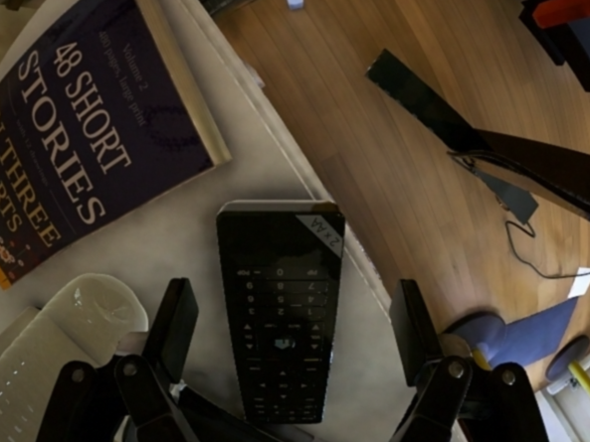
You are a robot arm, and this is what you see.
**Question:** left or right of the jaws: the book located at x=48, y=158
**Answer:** Left

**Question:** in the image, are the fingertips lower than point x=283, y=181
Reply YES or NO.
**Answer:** YES

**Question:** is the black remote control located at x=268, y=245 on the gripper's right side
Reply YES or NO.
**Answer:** NO

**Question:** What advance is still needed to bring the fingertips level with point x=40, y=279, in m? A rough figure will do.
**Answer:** 0.02 metres

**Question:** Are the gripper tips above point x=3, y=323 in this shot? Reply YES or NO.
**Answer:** YES

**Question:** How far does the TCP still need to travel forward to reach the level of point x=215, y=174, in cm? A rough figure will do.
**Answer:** 4 centimetres

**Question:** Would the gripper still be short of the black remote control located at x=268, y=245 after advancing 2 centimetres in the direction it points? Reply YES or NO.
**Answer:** NO

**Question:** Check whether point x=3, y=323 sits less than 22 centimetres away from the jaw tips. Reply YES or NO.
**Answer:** NO

